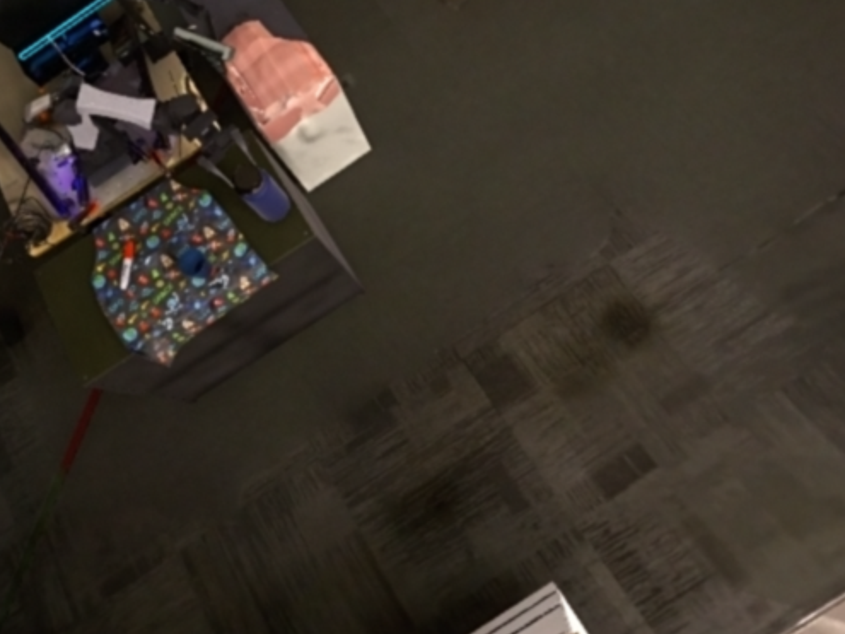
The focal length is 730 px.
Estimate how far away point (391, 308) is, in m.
2.624
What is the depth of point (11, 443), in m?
2.832
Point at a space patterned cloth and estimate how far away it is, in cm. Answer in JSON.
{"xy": [154, 317], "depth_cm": 199.6}
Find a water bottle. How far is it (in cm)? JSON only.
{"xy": [267, 195], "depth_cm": 184.0}
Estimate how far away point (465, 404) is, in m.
2.467
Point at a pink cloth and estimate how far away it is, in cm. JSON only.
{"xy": [273, 79], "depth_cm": 226.3}
